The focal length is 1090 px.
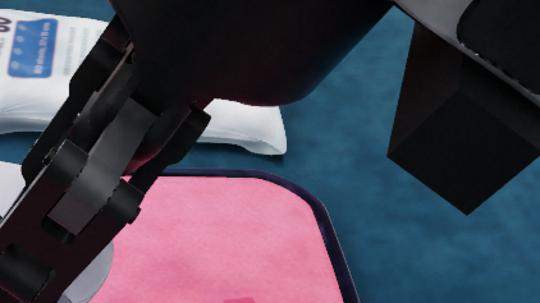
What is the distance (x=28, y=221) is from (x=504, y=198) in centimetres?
38.1

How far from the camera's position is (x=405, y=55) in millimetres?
721

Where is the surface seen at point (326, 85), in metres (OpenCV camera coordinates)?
(0.034, -0.040, 0.677)

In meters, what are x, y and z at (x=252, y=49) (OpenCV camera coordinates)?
(-0.004, -0.025, 0.271)

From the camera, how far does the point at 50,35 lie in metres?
0.618

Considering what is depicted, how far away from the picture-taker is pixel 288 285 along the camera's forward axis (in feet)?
1.680

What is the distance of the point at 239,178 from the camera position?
1.888 feet

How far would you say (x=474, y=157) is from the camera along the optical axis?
26.4 centimetres

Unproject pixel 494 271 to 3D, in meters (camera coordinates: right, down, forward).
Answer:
(0.109, 0.059, 0.555)

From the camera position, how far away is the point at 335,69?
2.276 ft

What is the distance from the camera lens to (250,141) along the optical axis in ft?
1.973

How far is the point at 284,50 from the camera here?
0.895 feet

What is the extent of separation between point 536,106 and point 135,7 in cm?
10.1

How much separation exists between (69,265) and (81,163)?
0.109ft

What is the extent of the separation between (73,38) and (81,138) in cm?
32.4

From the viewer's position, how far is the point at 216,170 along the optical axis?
576 millimetres
